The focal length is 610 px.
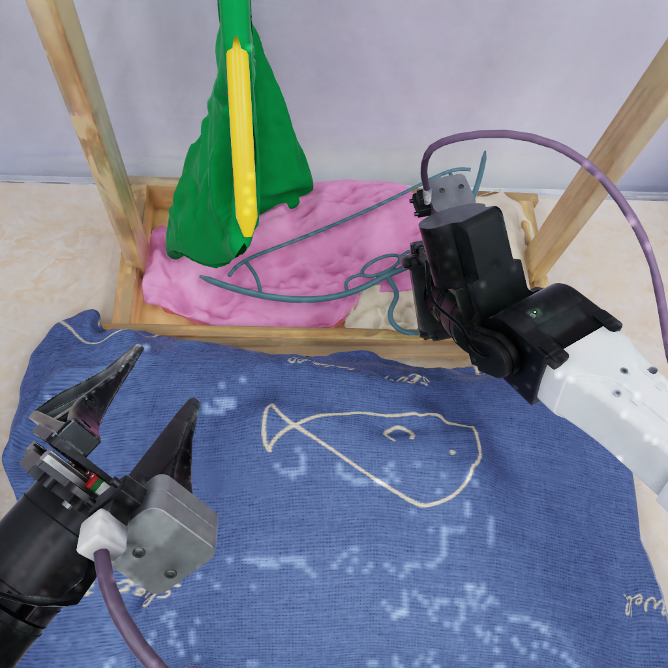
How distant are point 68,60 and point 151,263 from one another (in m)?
0.31

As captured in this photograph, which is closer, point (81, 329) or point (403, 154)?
point (81, 329)

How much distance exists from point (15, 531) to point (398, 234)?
59.0 cm

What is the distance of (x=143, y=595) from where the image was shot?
1.761 ft

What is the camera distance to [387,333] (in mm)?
760

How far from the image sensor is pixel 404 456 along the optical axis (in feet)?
1.87

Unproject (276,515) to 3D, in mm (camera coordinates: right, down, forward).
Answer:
(-52, 164, 552)

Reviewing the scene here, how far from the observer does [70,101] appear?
1.733ft

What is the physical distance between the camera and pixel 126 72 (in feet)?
2.50

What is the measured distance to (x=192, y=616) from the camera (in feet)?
1.74

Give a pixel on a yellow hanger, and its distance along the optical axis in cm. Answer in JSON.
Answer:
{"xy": [239, 94], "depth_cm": 38.1}

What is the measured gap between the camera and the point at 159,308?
80.1 centimetres

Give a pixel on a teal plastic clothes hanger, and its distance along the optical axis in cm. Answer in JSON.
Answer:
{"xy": [381, 274], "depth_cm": 73.2}

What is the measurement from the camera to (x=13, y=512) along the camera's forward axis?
33.1 cm

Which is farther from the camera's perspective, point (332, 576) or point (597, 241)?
point (597, 241)

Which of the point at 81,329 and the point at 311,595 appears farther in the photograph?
the point at 81,329

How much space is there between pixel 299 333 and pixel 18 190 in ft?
1.52

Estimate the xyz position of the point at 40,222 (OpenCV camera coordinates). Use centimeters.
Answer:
(-40.6, -15.4, 84.5)

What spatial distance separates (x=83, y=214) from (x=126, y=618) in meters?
0.73
